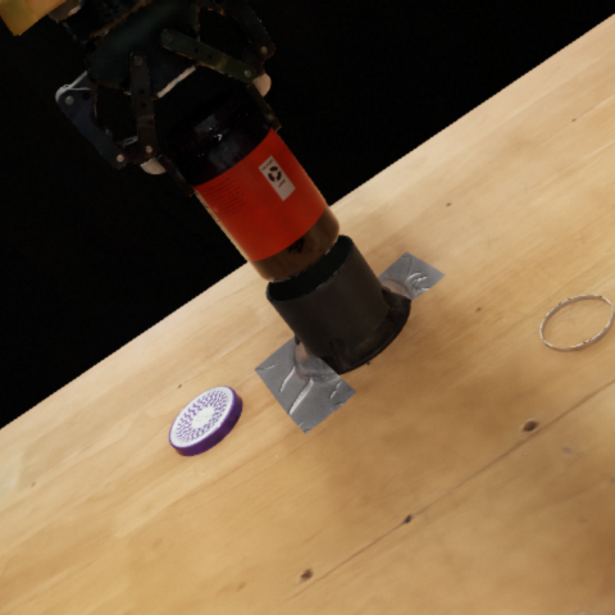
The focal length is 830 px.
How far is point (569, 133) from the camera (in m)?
0.732
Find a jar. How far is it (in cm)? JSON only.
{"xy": [223, 164], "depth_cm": 55.5}
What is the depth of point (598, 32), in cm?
85.8
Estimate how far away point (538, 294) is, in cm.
58.5
